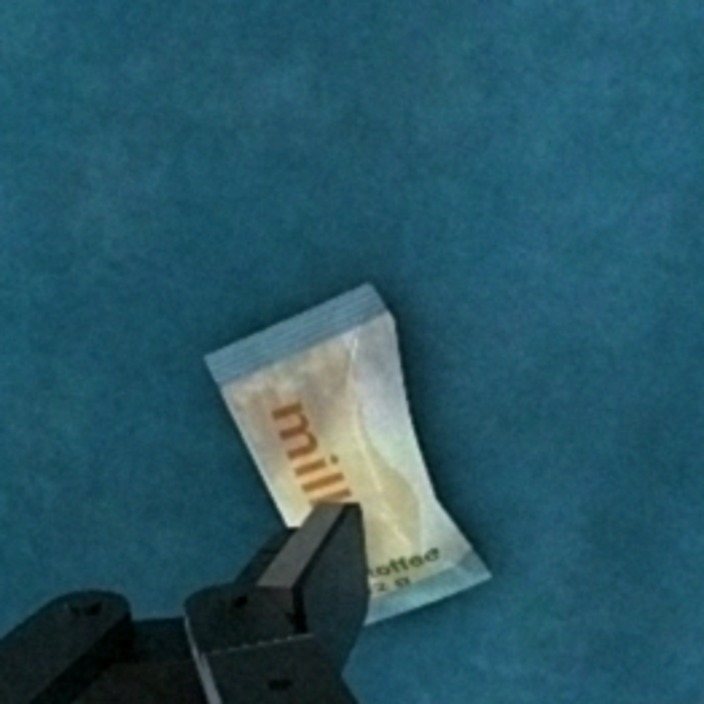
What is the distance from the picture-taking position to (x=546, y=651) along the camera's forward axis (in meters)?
0.20

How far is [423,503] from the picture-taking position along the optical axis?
189 millimetres

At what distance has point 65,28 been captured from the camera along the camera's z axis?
0.20 m

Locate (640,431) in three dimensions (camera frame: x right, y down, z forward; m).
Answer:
(0.062, 0.018, 0.183)

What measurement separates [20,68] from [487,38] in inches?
4.56

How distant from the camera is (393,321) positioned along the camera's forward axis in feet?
0.61

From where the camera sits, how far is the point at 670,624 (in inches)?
7.49

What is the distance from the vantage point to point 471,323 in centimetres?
18.6

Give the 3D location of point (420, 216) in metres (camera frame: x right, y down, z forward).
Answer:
(0.015, -0.029, 0.184)

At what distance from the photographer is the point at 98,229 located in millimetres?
203

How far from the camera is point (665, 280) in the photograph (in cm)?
17.5

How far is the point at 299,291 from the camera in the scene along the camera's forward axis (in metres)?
0.19

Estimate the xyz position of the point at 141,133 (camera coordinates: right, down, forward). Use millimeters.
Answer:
(-50, -49, 196)
